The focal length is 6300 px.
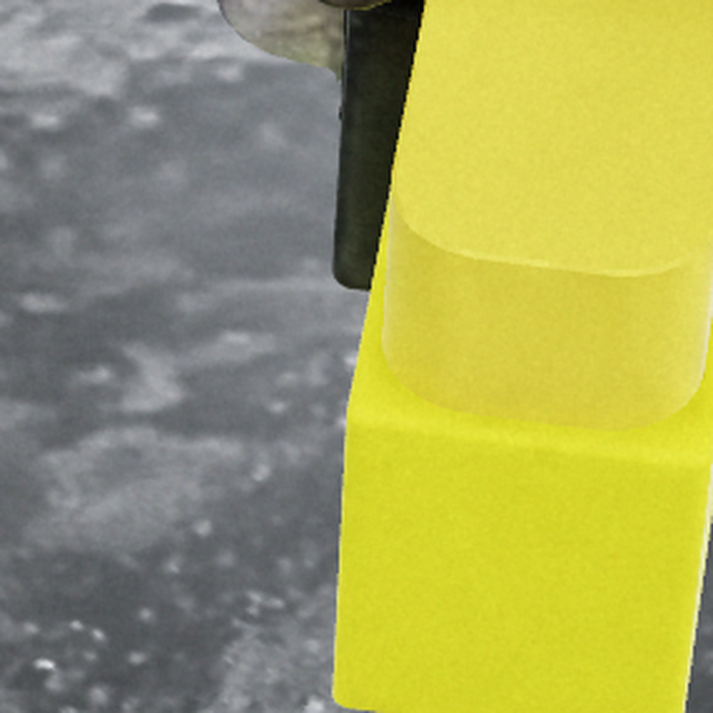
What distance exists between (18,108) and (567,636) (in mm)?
266

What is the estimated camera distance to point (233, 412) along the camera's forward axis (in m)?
0.773

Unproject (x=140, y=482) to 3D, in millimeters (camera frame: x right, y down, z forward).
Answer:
(-26, 15, 764)

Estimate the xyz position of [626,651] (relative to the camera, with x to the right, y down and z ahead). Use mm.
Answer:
(24, 26, 555)

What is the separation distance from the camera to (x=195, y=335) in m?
0.782

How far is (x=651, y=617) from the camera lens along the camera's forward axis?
552 mm

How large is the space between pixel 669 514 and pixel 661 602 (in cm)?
1.1

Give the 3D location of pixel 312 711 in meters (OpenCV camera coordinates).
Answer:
(-0.005, 0.042, 0.740)

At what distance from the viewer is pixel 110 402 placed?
2.535 feet

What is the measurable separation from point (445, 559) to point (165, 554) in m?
0.208

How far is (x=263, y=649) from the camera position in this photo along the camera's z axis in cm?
74.6

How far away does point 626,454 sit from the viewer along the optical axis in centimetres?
53.8

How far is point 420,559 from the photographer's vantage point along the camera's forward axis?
55.1cm

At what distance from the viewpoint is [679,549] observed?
0.545 metres

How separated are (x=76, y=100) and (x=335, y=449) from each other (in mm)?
68

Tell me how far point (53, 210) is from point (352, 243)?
21.9cm

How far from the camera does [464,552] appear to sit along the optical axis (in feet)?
1.802
